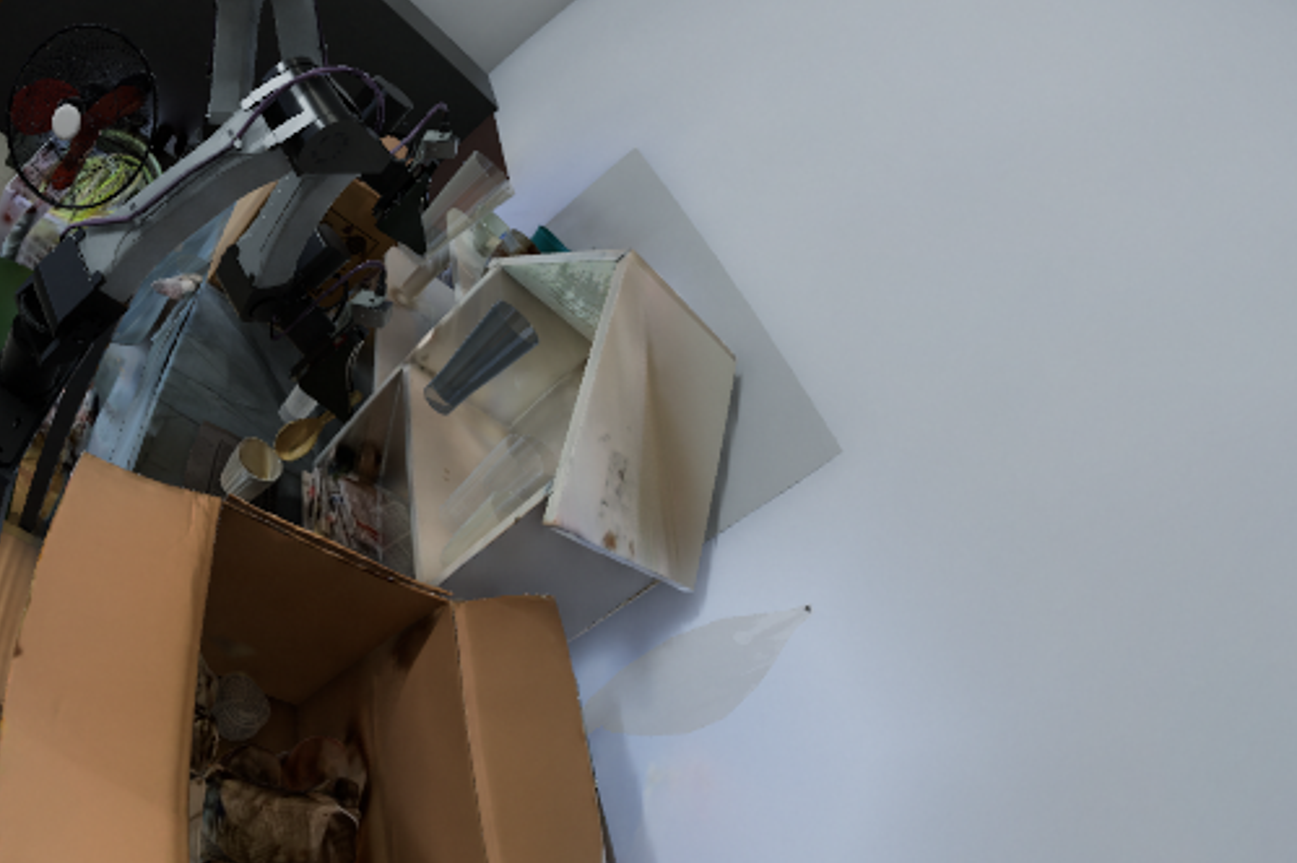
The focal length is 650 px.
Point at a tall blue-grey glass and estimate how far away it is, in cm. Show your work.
Position in the image: (466, 378)
Endpoints: (432, 407), (523, 317)
Size in pixels = sqrt((523 - 432)^2 + (407 - 317)^2) = 128 px
Real size ≈ 18.2 cm
Distance = focal length * real size / size in pixels = 650 * 18.2 / 128 = 92.4 cm
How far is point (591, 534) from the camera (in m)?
0.586
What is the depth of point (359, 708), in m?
0.606
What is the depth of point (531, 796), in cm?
47.1
